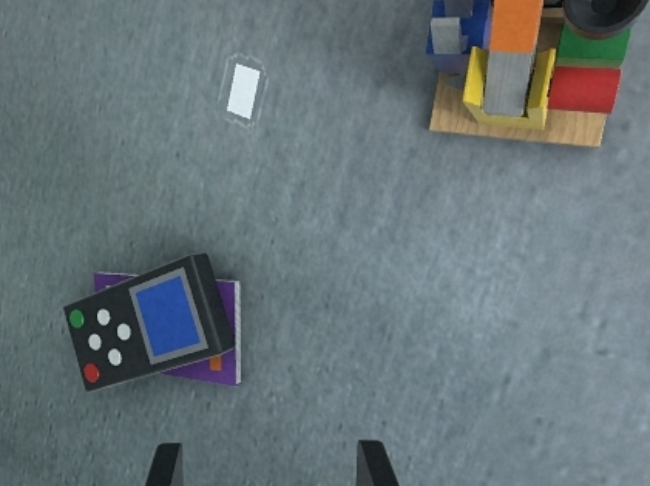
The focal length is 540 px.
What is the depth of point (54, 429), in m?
0.40
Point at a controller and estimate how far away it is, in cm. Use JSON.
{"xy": [158, 304], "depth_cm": 31.9}
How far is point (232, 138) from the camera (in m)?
0.32
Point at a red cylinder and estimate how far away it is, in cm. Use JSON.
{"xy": [589, 90], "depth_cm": 18.3}
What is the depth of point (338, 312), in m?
0.29
